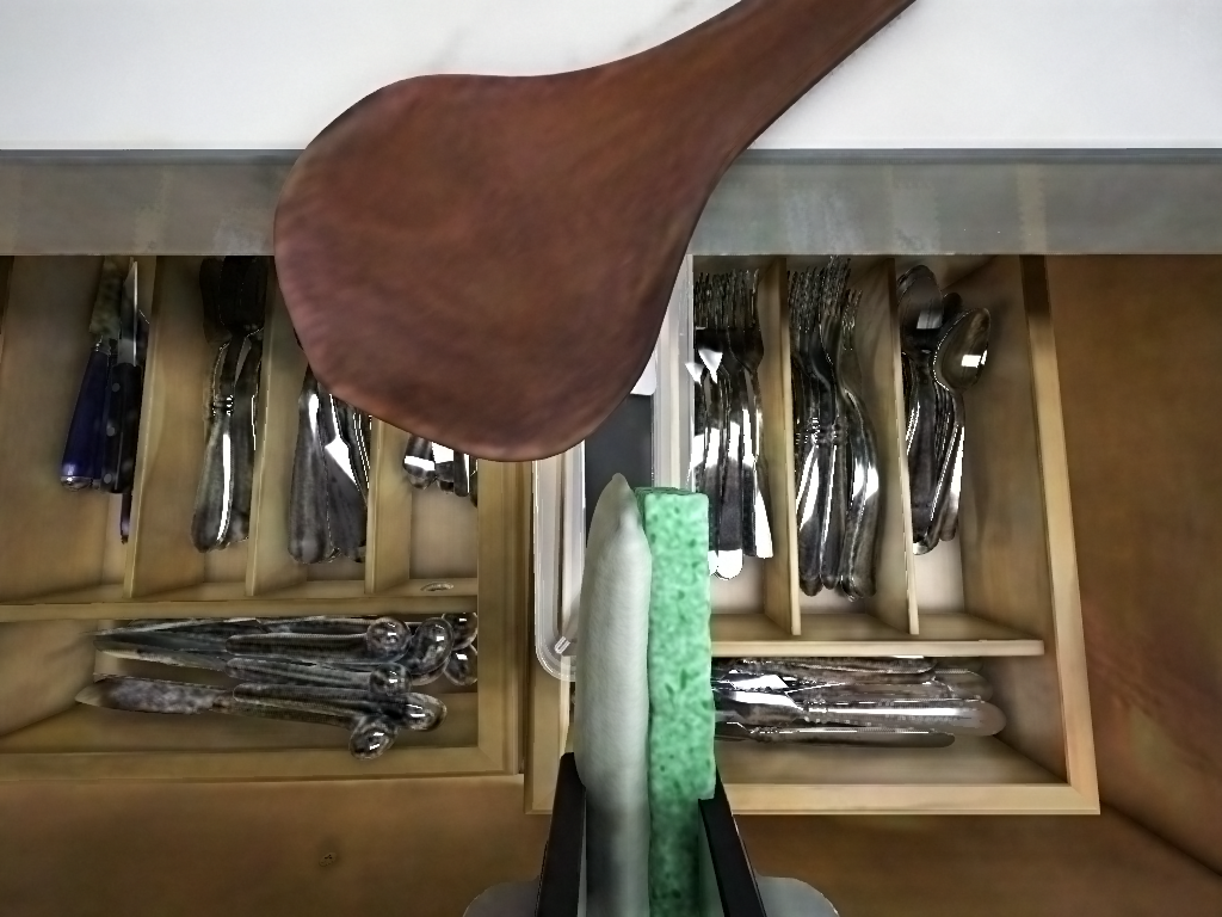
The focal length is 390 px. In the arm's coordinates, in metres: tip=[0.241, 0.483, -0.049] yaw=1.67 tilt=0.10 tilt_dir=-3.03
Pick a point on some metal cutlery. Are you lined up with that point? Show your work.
Metal cutlery: at (340, 493)
Where the gripper would land: (628, 689)
Gap right in the picture ≈ -0.170 m
Gap up in the picture ≈ 0.071 m
Picture right, in the arm's axes = (cos(yaw), sin(yaw)) = (cos(1.67), sin(1.67)) = (-0.099, 0.995)
Picture up, in the arm's axes = (-sin(yaw), cos(yaw)) = (-0.995, -0.099)
Move = gap right × picture right + gap up × picture up = -0.170 × (-0.099, 0.995) + 0.071 × (-0.995, -0.099) = (-0.054, -0.176) m
New position = tip + move = (0.241, 0.483) + (-0.054, -0.176) = (0.187, 0.307) m
Distance to move = √((-0.054)² + (-0.176)²) = 0.184 m
Lined up (within 0.02 m)? 0.184 ≥ 0.02, so no
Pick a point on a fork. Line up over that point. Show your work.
Fork: at (827, 331)
Where the gripper would land: (628, 689)
Gap right in the picture ≈ 0.127 m
Gap up in the picture ≈ 0.171 m
Picture right, in the arm's axes = (cos(yaw), sin(yaw)) = (cos(1.67), sin(1.67)) = (-0.099, 0.995)
Picture up, in the arm's axes = (-sin(yaw), cos(yaw)) = (-0.995, -0.099)
Move = gap right × picture right + gap up × picture up = 0.127 × (-0.099, 0.995) + 0.171 × (-0.995, -0.099) = (-0.183, 0.109) m
New position = tip + move = (0.241, 0.483) + (-0.183, 0.109) = (0.058, 0.592) m
Distance to move = √((-0.183)² + 0.109²) = 0.213 m
Lined up before the move (within 0.02 m)? 0.213 ≥ 0.02, so no
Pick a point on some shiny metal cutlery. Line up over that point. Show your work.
Shiny metal cutlery: at (394, 684)
Where the gripper would land: (628, 689)
Gap right in the picture ≈ -0.116 m
Gap up in the picture ≈ -0.026 m
Picture right, in the arm's axes = (cos(yaw), sin(yaw)) = (cos(1.67), sin(1.67)) = (-0.099, 0.995)
Picture up, in the arm's axes = (-sin(yaw), cos(yaw)) = (-0.995, -0.099)
Move = gap right × picture right + gap up × picture up = -0.116 × (-0.099, 0.995) + (-0.026) × (-0.995, -0.099) = (0.037, -0.113) m
New position = tip + move = (0.241, 0.483) + (0.037, -0.113) = (0.278, 0.370) m
Distance to move = √(0.037² + (-0.113)²) = 0.119 m
Lined up before the move (within 0.02 m)? 0.119 ≥ 0.02, so no
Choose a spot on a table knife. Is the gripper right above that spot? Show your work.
Table knife: at (851, 712)
Where the gripper would land: (628, 689)
Gap right in the picture ≈ 0.134 m
Gap up in the picture ≈ -0.056 m
Picture right, in the arm's axes = (cos(yaw), sin(yaw)) = (cos(1.67), sin(1.67)) = (-0.099, 0.995)
Picture up, in the arm's axes = (-sin(yaw), cos(yaw)) = (-0.995, -0.099)
Move = gap right × picture right + gap up × picture up = 0.134 × (-0.099, 0.995) + (-0.056) × (-0.995, -0.099) = (0.042, 0.139) m
New position = tip + move = (0.241, 0.483) + (0.042, 0.139) = (0.283, 0.622) m
Distance to move = √(0.042² + 0.139²) = 0.145 m
Lined up (within 0.02 m)? 0.145 ≥ 0.02, so no
